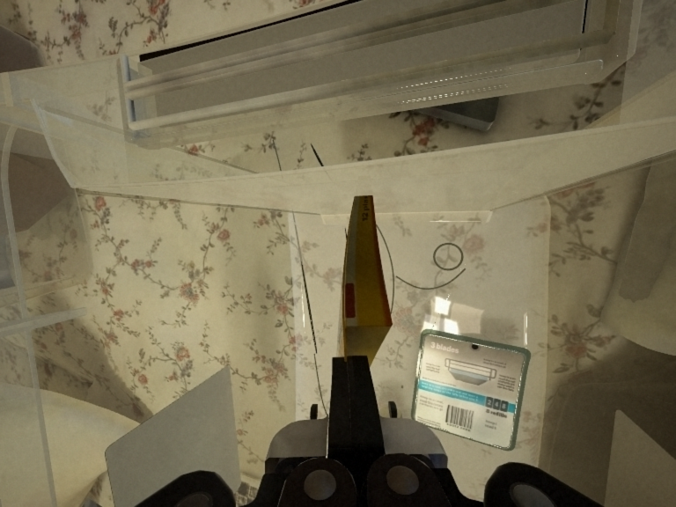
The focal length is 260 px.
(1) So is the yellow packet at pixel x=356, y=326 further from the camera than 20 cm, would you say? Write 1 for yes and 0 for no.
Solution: 0
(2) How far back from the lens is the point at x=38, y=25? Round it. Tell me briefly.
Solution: Around 47 cm.
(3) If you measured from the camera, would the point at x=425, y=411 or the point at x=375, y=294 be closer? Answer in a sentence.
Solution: I'd say the point at x=375, y=294.
